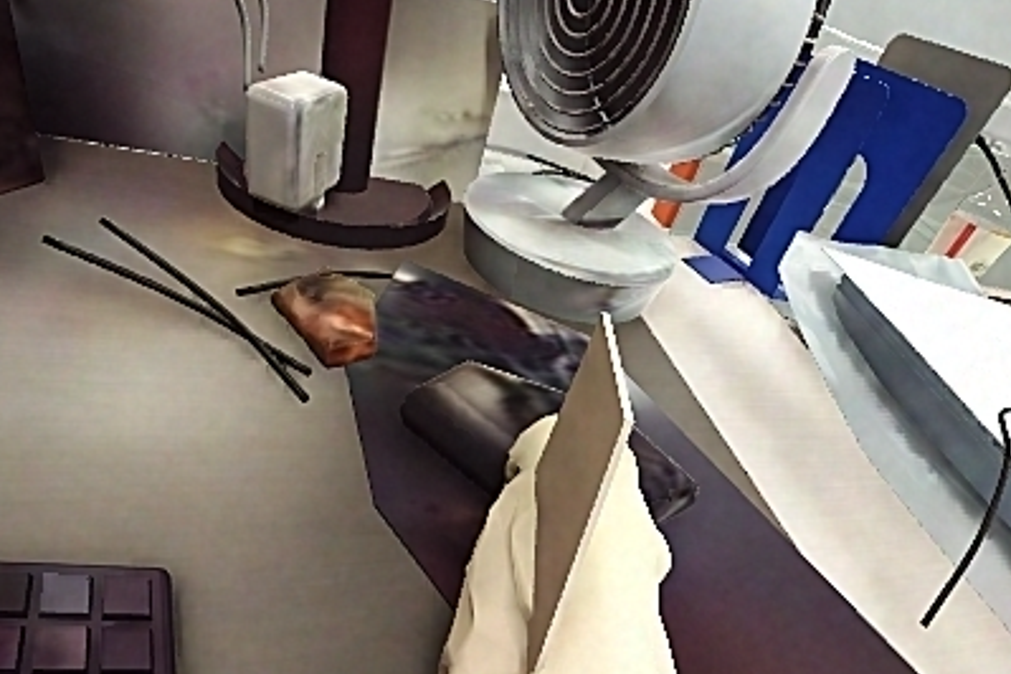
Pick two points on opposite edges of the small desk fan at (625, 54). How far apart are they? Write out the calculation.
Actual size ≈ 23.5 cm
Edge pixels: (497, 34), (843, 89)
Size in pixels = √((843 - 497)² + (89 - 34)²) = 350 px
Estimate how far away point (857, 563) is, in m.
0.333
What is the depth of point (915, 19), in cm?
78.7
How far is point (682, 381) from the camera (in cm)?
42.6
